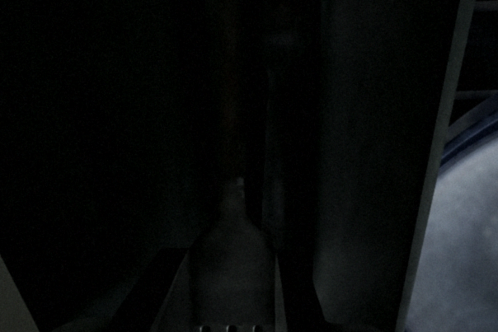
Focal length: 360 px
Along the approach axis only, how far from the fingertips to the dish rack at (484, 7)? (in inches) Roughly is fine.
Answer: 2 in
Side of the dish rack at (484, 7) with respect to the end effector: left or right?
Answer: Right
